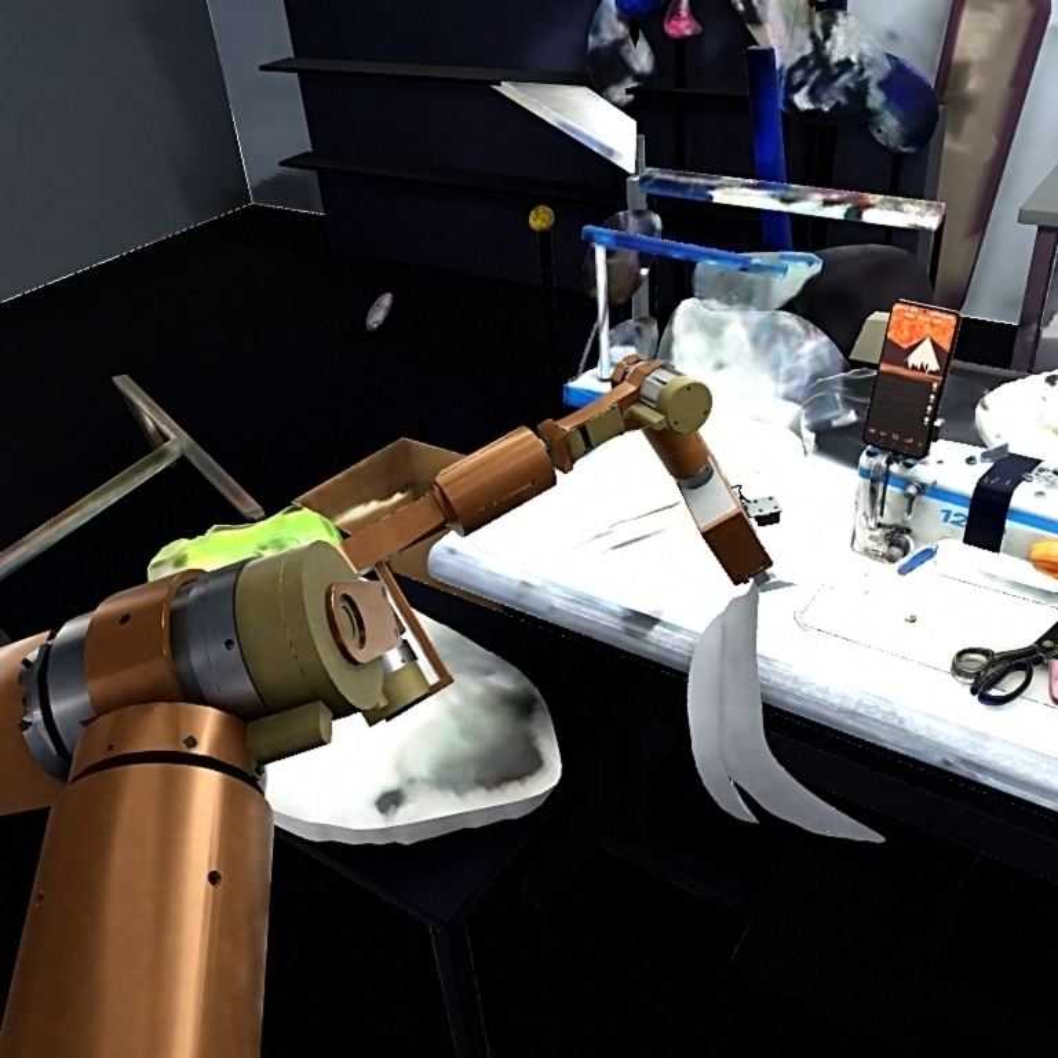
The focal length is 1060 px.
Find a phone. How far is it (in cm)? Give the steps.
Location: (912, 393)
Opposite edges: (892, 451), (928, 305)
Apparent size = sqrt((928 - 892)^2 + (451 - 305)^2) = 150 px
Real size ≈ 16.2 cm
Distance from the camera = focal length * real size / apparent size = 1060 * 16.2 / 150 = 114.5 cm
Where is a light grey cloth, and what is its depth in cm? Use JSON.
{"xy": [726, 678], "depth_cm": 123.5}
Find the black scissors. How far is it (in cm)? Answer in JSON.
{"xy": [1046, 646], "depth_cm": 122.4}
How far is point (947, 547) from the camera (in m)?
1.377
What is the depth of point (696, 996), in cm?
170.3
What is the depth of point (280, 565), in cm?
42.2
